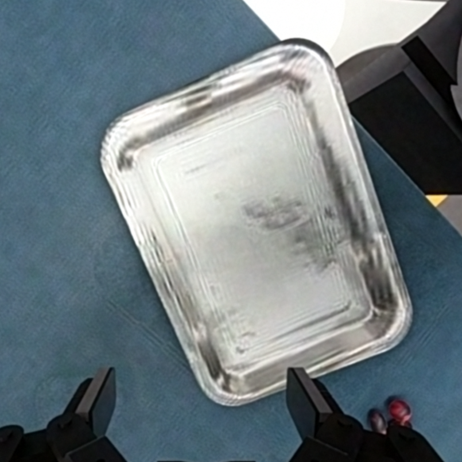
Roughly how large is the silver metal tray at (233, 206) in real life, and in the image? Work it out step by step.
True size ≈ 26.2 cm
Edge pixels: (201, 77), (331, 371)
Apparent size = sqrt((331 - 201)^2 + (371 - 77)^2) = 321 px
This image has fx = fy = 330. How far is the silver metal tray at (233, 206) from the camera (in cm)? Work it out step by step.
Distance = focal length * true size / apparent size = 330 * 26.2 / 321 = 26.9 cm
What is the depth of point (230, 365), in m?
0.30
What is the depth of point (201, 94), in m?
0.25
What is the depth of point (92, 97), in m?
0.27
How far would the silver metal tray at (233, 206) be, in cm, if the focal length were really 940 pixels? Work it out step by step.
Distance = focal length * true size / apparent size = 940 * 26.2 / 321 = 76.7 cm
